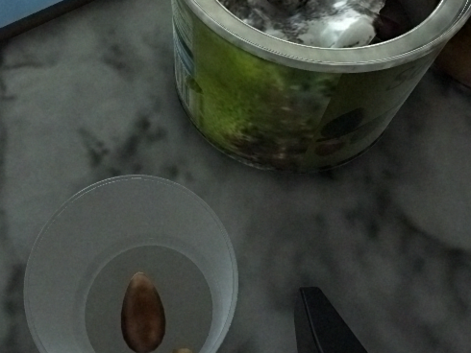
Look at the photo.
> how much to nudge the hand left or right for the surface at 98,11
Left: 26 mm
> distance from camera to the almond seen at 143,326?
139 mm
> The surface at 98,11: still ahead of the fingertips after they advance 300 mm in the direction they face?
No
